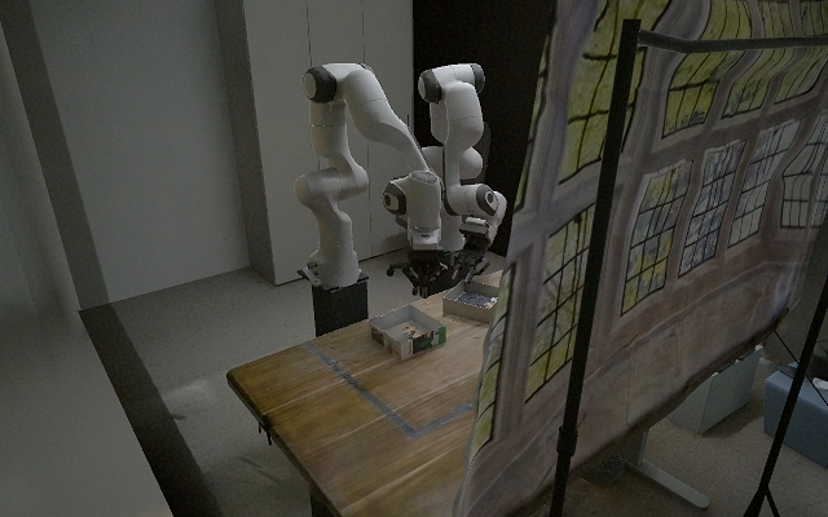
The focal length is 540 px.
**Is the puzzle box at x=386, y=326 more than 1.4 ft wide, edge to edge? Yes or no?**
no

